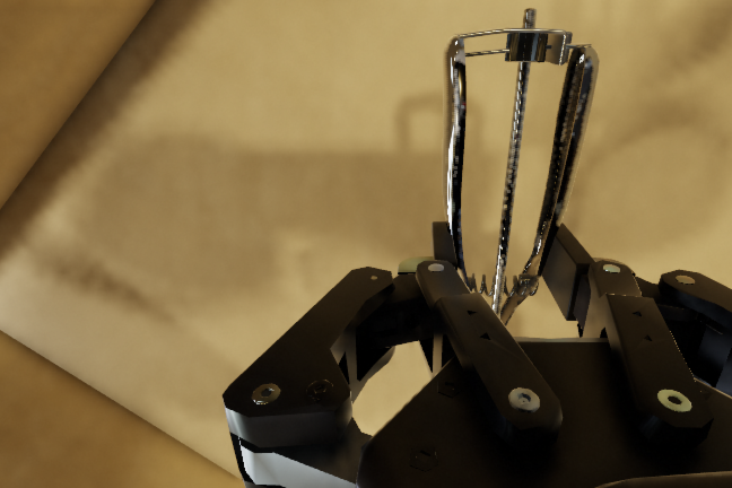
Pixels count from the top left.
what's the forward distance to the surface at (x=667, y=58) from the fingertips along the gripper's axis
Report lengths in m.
Roughly 0.082 m.
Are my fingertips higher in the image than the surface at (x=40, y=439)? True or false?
True.
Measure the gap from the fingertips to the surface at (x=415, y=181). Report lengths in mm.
Roughly 95 mm.
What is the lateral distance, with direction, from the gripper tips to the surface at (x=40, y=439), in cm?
Left by 30.1 cm.
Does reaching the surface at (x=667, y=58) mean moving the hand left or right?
Right.
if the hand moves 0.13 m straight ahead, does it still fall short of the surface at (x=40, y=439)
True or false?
False.
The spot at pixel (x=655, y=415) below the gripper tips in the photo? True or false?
True.
